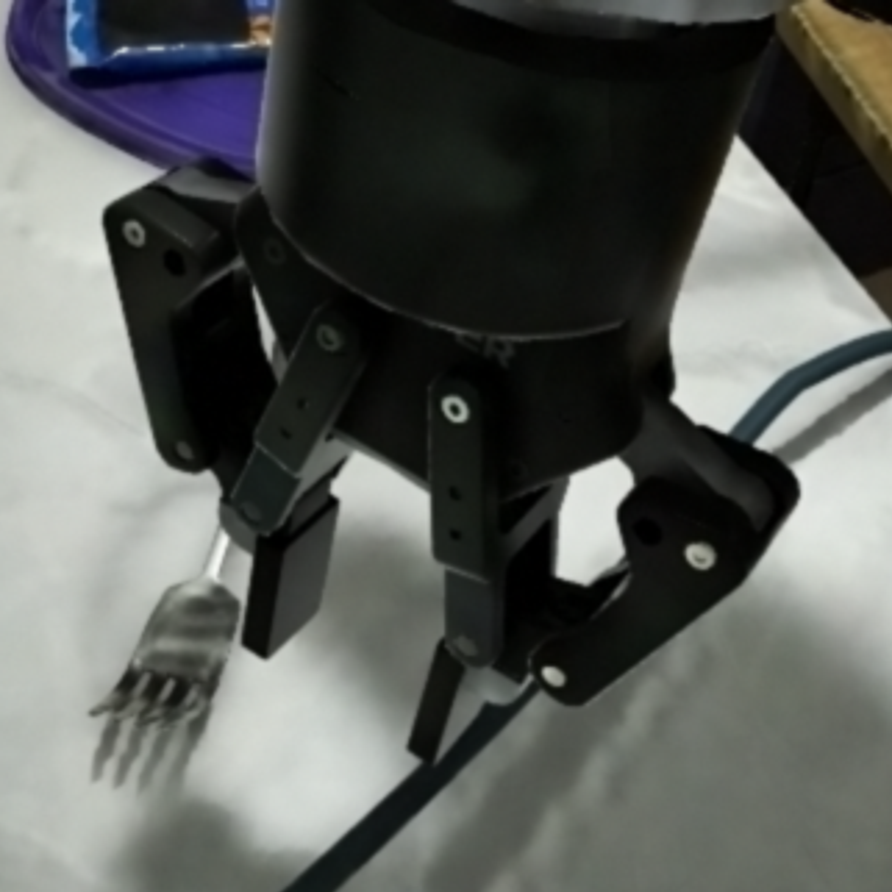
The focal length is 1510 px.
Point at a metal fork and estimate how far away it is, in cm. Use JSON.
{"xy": [176, 643], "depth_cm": 44.0}
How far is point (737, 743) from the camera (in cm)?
43.9
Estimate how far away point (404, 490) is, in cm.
48.2
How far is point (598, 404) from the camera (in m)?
0.248
